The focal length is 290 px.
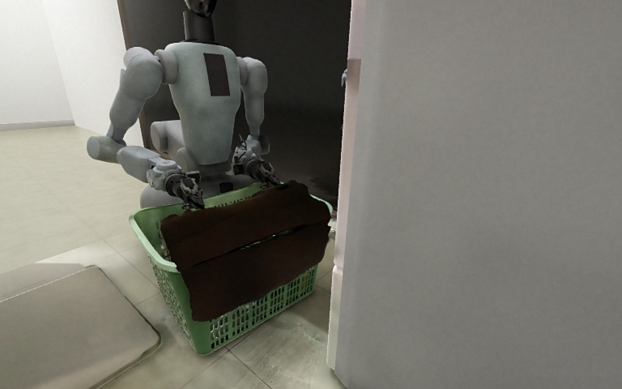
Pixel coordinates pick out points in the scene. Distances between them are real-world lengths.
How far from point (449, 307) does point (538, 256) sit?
164 mm

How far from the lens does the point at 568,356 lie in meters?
0.40

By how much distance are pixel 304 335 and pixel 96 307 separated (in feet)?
2.21

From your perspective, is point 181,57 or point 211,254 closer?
point 211,254

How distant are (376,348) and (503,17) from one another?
60.8 centimetres

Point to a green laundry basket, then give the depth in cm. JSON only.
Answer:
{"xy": [199, 336], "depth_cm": 75.8}

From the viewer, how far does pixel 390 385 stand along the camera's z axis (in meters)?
0.62

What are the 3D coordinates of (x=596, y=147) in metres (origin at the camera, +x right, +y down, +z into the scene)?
(0.320, -0.052, 0.323)

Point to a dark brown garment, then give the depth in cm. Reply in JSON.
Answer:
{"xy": [220, 287], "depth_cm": 66.3}

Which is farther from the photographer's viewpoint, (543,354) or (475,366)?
(475,366)

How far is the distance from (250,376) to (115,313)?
49.5 cm

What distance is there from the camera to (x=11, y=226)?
1.44m

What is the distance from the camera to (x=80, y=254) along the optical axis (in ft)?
4.04

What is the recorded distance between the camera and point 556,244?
0.37 metres

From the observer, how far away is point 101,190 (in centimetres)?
191.4

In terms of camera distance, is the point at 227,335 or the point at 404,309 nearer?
the point at 404,309

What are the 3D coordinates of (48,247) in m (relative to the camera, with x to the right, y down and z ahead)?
(-1.161, 0.235, 1.274)

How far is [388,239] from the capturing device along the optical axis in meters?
0.52

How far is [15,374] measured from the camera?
0.71 m
